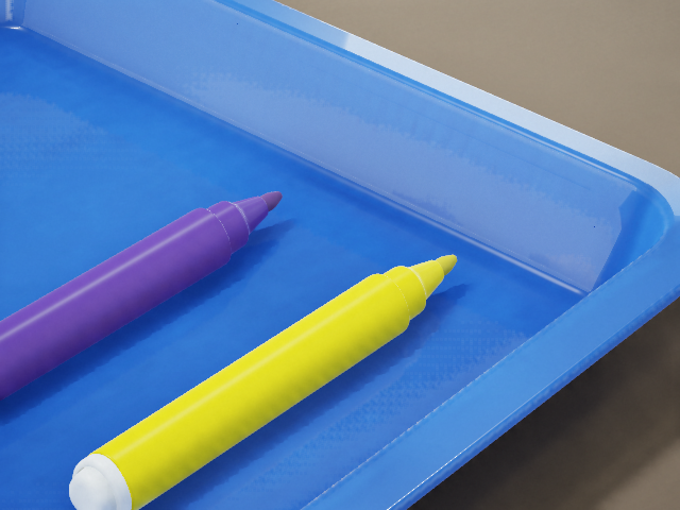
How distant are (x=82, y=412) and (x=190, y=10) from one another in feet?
0.502

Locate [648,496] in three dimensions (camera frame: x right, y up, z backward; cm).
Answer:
(6.8, -5.3, -52.8)

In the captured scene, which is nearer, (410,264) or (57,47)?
(410,264)

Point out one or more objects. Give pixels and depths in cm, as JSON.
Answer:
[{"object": "purple pen", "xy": [157, 266], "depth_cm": 56.7}, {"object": "yellow pen", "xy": [270, 388], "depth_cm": 53.1}]

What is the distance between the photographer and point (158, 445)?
508 mm

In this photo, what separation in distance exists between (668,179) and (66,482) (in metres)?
0.167

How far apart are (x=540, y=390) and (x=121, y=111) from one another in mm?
188

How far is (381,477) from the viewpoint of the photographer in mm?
482

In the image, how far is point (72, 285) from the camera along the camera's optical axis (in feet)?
1.817

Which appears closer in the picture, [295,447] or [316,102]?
[295,447]

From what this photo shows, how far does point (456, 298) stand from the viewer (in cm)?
58.5

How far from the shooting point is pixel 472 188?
23.84 inches

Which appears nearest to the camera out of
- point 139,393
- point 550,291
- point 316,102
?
point 139,393

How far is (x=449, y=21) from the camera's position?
0.710m

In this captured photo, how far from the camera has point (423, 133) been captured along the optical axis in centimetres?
61.2

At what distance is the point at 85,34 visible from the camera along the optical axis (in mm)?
675

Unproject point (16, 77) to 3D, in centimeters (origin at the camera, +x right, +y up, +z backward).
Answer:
(-8.9, 4.9, -66.5)

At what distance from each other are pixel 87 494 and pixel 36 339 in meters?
0.053
